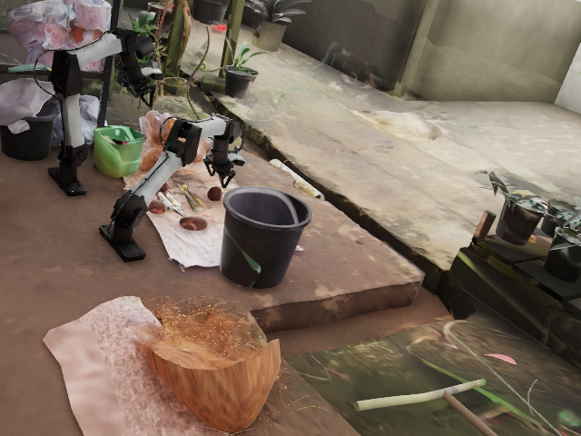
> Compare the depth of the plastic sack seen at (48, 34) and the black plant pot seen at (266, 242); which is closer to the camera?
Going with the black plant pot.
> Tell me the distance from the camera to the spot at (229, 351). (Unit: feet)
The spot at (229, 351) sits about 5.3 feet away.
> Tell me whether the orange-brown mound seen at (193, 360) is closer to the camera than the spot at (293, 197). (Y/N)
Y.
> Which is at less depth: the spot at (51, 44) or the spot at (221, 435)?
That would be the spot at (221, 435).
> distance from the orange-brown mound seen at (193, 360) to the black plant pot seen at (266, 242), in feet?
About 1.5 feet.
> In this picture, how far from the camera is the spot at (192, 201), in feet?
Its depth is about 7.8 feet.
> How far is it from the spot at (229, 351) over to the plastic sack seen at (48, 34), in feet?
approx 4.6 feet
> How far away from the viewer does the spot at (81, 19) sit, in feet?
Somewhere near 7.5 feet.
